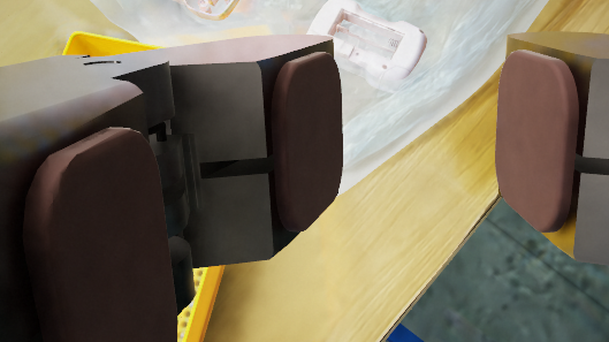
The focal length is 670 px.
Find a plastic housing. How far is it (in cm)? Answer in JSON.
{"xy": [403, 54], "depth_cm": 49.2}
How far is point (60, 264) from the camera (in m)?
0.054
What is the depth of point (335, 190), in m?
0.135
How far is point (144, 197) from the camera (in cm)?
6.9
